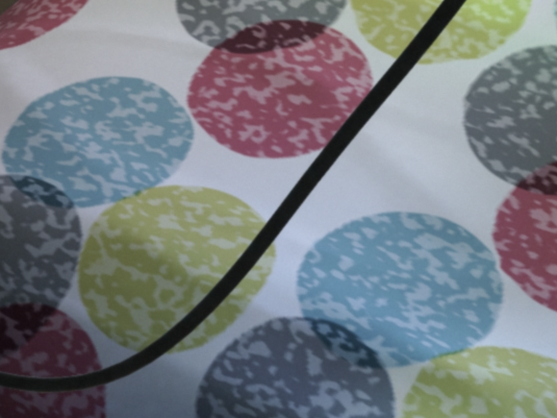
> Roughly how far is the point at (x=354, y=124) from the point at (x=91, y=383) in the actual scene? Tell me briefly.
My estimate is 13.4 cm.
> Estimate the distance from the camera to the point at (x=311, y=173). Tell me briefly.
Maybe 64.6 cm.
> Which sits further from the lens, the point at (x=429, y=41) or the point at (x=78, y=383)? Tell me briefly.
The point at (x=78, y=383) is farther.
> Now find how far the point at (x=311, y=173) is from the point at (x=429, y=41). Tell me briefly.
Around 5.8 cm, point to point.
